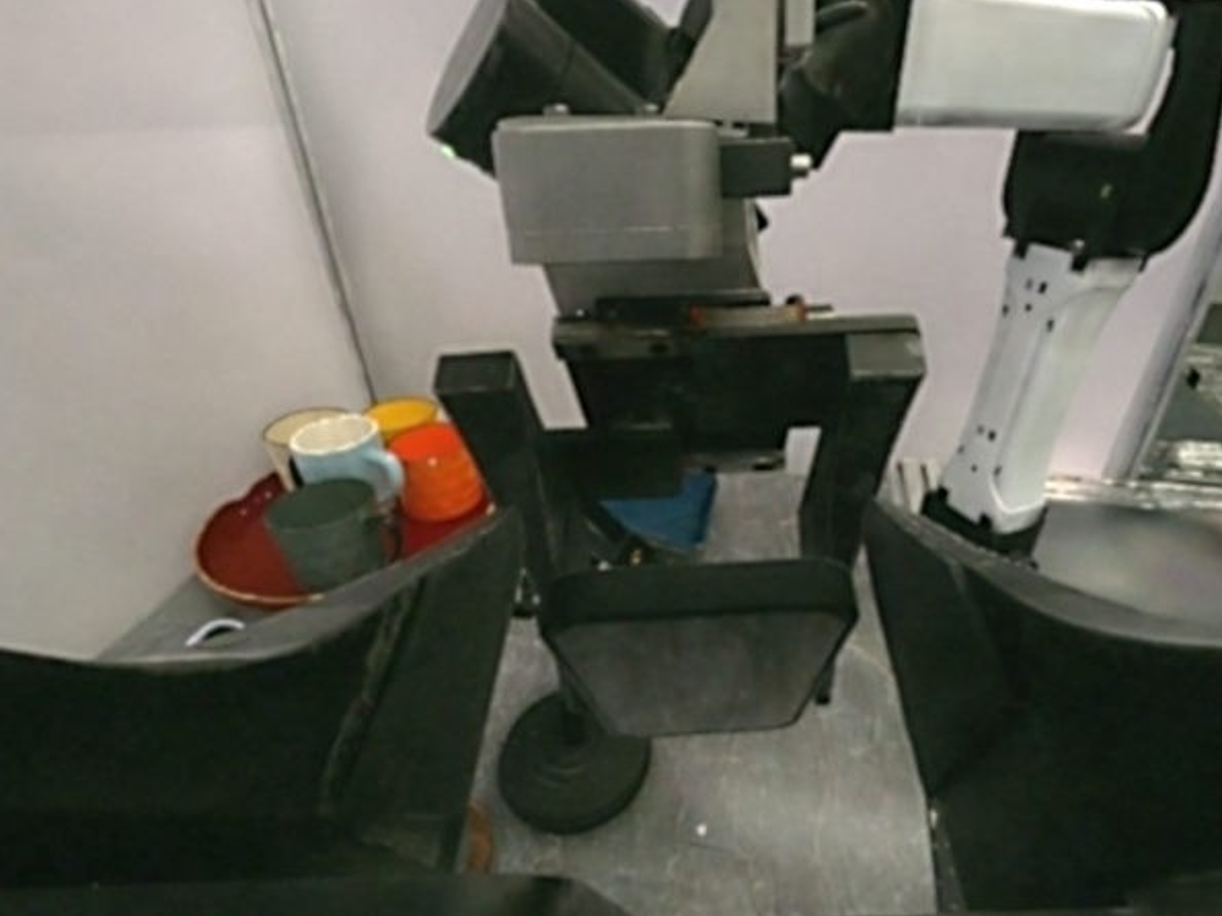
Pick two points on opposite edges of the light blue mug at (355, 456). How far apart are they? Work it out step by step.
Real span: about 12.5 cm
Opposite edges: (295, 432), (402, 475)
Span in the image = sqrt((402 - 295)^2 + (475 - 432)^2) = 115 px
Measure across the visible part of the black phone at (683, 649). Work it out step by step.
Real span: about 7.4 cm
Opposite edges: (552, 657), (845, 641)
Span in the image = sqrt((845 - 552)^2 + (657 - 641)^2) = 293 px
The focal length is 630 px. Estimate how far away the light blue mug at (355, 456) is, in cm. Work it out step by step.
Depth = focal length * real span / span in the image = 630 * 12.5 / 115 = 68.5 cm
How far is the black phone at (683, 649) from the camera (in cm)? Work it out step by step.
Depth = focal length * real span / span in the image = 630 * 7.4 / 293 = 15.9 cm
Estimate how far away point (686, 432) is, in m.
0.246
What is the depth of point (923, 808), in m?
0.440
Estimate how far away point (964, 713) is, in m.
0.100
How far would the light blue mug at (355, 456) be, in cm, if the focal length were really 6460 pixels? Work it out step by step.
Depth = focal length * real span / span in the image = 6460 * 12.5 / 115 = 702.2 cm
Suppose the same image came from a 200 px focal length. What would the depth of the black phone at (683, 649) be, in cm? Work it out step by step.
Depth = focal length * real span / span in the image = 200 * 7.4 / 293 = 5.1 cm
